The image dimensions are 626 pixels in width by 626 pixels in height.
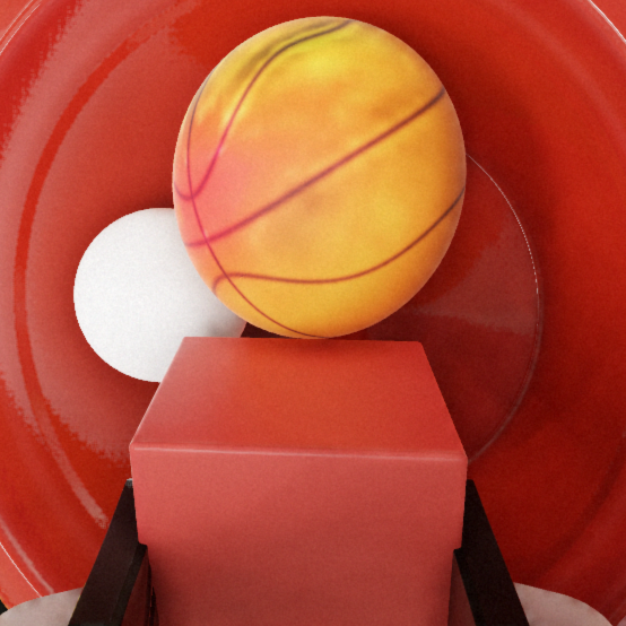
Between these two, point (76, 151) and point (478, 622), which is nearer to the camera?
point (478, 622)

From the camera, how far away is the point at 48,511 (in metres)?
0.172

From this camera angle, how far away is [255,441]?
110 mm

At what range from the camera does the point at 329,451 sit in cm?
10.8

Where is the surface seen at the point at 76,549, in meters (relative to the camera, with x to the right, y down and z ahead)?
(-0.051, 0.051, 0.170)

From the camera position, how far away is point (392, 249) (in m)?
0.134

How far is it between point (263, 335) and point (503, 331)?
0.192 feet

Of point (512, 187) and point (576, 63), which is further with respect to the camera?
point (512, 187)

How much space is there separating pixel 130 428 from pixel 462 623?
4.26 inches

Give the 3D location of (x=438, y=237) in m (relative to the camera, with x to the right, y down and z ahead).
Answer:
(0.023, -0.014, 0.142)

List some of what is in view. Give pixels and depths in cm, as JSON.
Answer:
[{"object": "orange ball", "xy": [310, 189], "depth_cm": 12.7}]

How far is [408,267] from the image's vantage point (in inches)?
5.47

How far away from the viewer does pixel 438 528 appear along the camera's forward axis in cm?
11.2

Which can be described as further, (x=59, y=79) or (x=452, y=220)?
(x=59, y=79)

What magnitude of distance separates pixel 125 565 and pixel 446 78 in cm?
11.2

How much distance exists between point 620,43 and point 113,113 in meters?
0.108

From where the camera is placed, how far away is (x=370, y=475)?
4.28 inches

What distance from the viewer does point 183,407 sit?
0.395 ft
